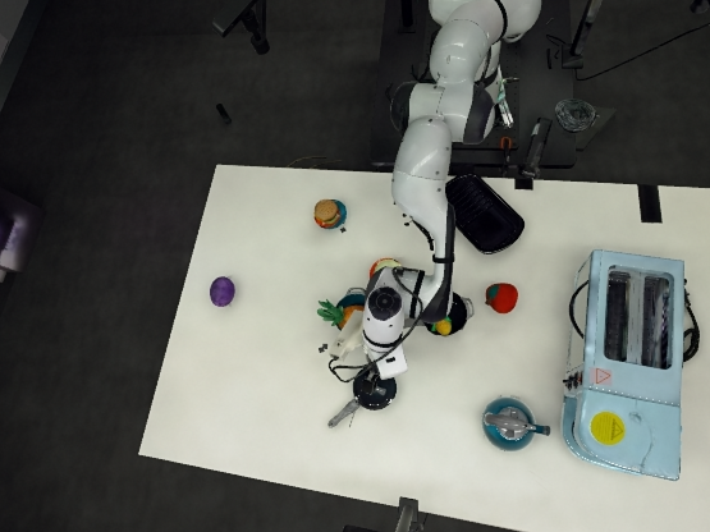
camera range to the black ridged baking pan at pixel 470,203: 4.4 feet.
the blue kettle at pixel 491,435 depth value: 3.6 feet.
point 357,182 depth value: 4.7 feet.
